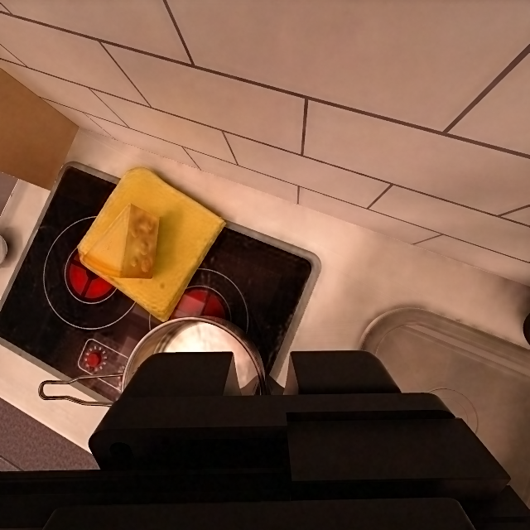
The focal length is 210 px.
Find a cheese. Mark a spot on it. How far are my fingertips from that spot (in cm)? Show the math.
Where the fingertips would meet: at (262, 381), depth ~ 14.7 cm
Cheese: at (116, 243), depth ~ 15.4 cm
Forward = object depth - fingertip depth = 15.4 - 14.7 = 0.7 cm
Right of the fingertips ~ -10.6 cm
Down from the fingertips ~ -9.5 cm
Straight-line distance = sqrt(forward**2 + right**2 + down**2) = sqrt(0.7**2 + (-10.6)**2 + (-9.5)**2) = 14.3 cm
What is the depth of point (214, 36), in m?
0.072
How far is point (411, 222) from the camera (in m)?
0.140
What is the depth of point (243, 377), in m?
0.159
